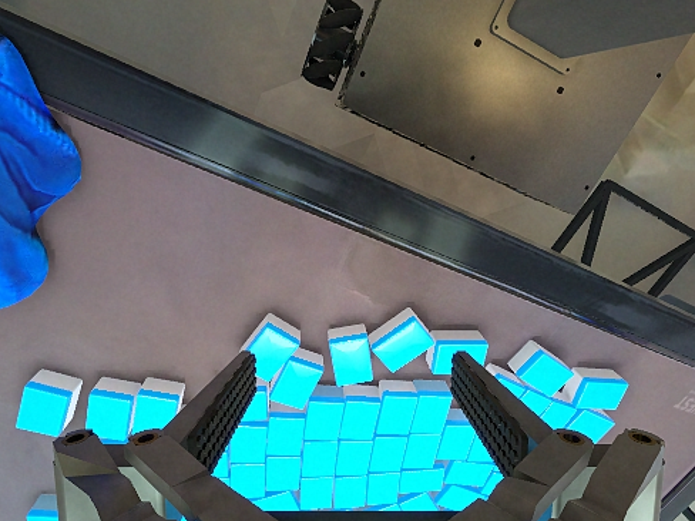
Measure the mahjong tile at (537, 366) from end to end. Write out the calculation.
True span ≈ 5.7 cm
Edges: (519, 350), (561, 388)
Span in the image = √((561 − 519)² + (388 − 350)²) = 57 px
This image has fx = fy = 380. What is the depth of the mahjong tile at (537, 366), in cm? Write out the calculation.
Distance = focal length × true span / span in the image = 380 × 5.7 / 57 = 38.0 cm
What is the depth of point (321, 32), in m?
0.793
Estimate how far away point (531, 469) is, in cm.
8.7
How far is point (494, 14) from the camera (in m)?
0.655
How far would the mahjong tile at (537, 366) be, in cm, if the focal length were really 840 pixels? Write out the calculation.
Distance = focal length × true span / span in the image = 840 × 5.7 / 57 = 84.0 cm
